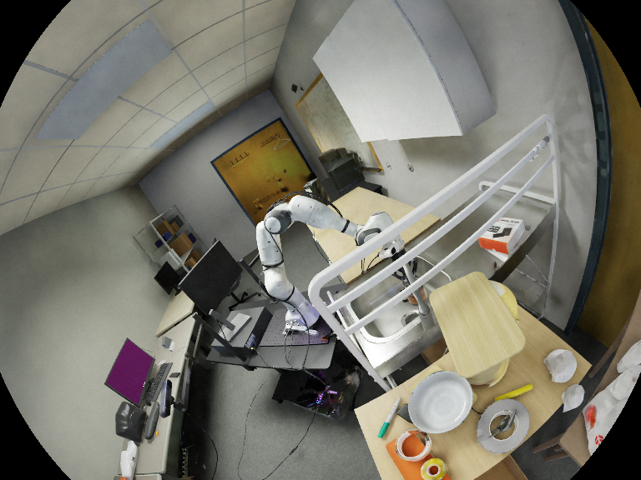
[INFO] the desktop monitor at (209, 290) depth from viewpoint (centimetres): 143.7
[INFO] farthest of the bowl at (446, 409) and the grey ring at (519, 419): bowl
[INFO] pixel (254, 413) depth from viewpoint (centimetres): 173.9
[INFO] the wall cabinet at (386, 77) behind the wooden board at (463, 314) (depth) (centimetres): 52.7
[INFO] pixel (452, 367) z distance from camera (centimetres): 58.2
